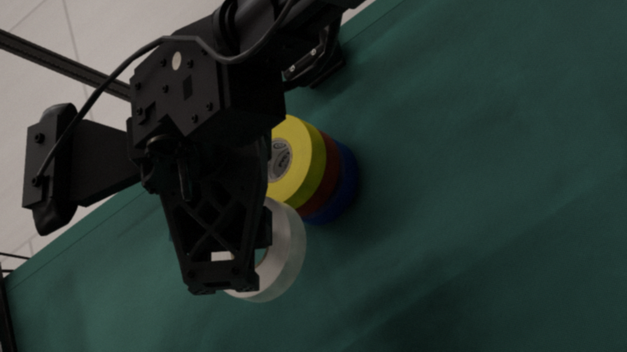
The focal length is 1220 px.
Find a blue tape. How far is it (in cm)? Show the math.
Location: (339, 193)
Opposite edges: (320, 225), (349, 148)
Apparent size = sqrt((349 - 320)^2 + (225 - 148)^2) = 82 px
Actual size ≈ 6.7 cm
Distance from the camera = focal length * actual size / apparent size = 1220 * 6.7 / 82 = 99.7 cm
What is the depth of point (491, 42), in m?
0.956
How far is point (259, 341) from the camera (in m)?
1.008
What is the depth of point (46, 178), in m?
0.781
